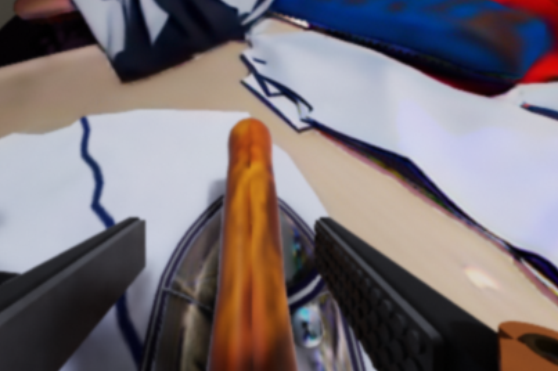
1. Relative to my fingertips, how far to the side is the spot at 22,229? Use inches.
Left: 8.2 in.
2. Robot, how far forward along the approach axis is the spot at 299,115 from your fingertips? Use inches.
8.8 in.
3. In the approach direction, what's the distance between the fingertips and the spot at 22,229? Use inches.
4.6 in.
4. Measured only along the gripper's pointing direction, how far away from the fingertips is the spot at 266,166? Use inches.
1.0 in.
5. Please report the left/right offset of the spot at 299,115 from the gripper. Use inches.
Right: 3.3 in.
6. How far should the fingers shift up or down, in the wrist frame, to be in line with the spot at 266,166? Use inches.
Up: 1.1 in.
7. What's the horizontal offset of the spot at 266,166 from the tool tip in this view? Use inches.
Right: 0.7 in.
